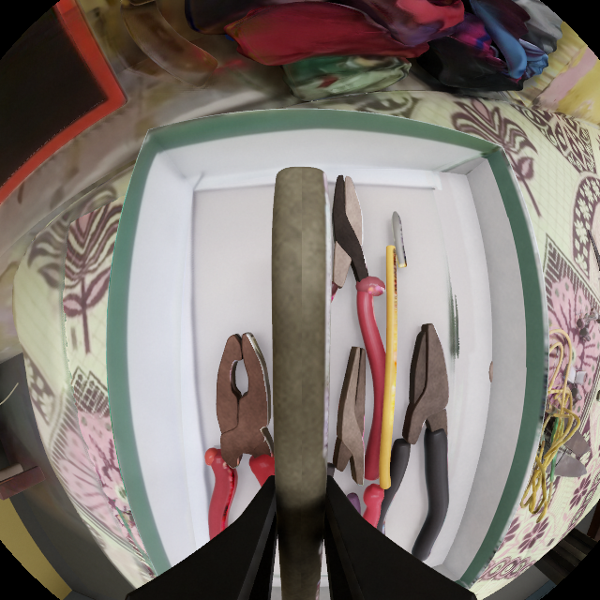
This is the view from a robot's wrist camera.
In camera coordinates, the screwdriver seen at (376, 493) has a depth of 124 mm.
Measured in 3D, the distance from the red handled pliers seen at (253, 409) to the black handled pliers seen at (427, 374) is 102 mm.
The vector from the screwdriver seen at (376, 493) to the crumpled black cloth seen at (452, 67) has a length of 366 mm.
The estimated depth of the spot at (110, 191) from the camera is 173 mm.
